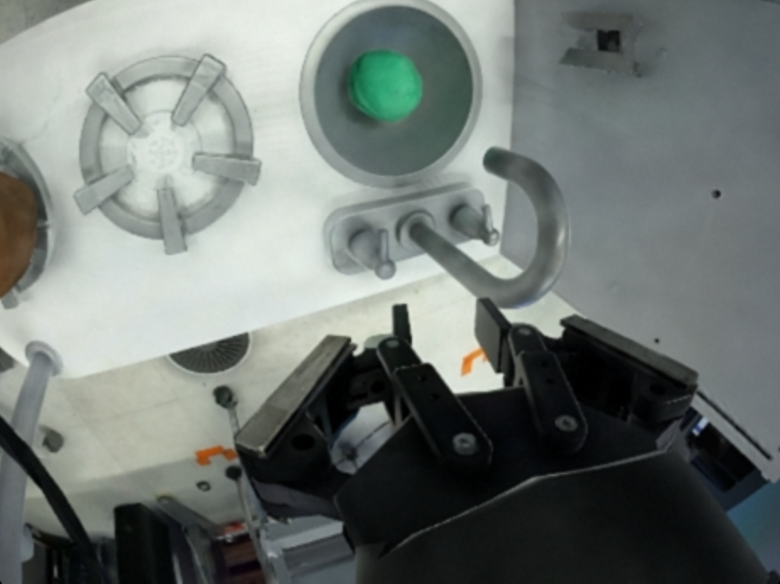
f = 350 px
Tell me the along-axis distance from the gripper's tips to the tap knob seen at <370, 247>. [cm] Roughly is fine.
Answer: 10
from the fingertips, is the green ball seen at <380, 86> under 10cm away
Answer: nope
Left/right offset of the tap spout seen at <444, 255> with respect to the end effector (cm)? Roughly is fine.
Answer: 2 right
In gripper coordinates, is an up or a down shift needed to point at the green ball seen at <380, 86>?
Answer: up
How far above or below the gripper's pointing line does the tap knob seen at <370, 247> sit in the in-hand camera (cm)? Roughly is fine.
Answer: 1 up
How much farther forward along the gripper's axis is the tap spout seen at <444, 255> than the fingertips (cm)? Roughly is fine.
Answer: 9
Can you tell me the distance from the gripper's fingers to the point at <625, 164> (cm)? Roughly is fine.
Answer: 19
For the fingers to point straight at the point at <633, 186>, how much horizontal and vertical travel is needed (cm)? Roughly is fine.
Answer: 16 right, 7 up
